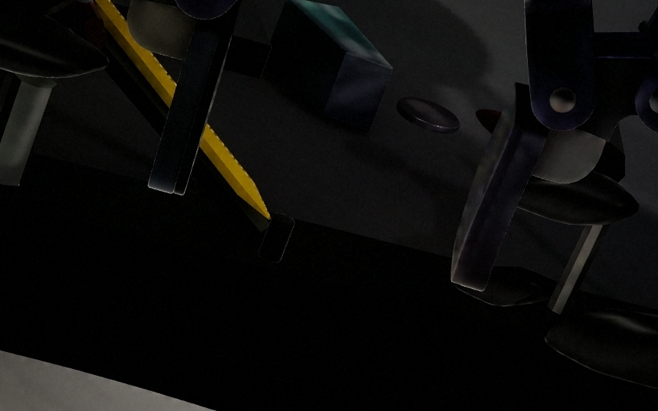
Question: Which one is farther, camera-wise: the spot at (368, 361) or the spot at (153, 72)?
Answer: The spot at (368, 361)

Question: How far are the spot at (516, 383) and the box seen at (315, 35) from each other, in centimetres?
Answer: 16.8 centimetres

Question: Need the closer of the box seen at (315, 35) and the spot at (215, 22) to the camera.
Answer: The spot at (215, 22)

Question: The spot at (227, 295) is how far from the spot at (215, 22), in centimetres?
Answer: 57.8 centimetres

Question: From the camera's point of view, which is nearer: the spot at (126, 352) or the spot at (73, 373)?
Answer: The spot at (73, 373)

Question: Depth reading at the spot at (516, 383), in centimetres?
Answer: 117.5 centimetres

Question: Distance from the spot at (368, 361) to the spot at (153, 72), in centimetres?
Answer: 20.5 centimetres

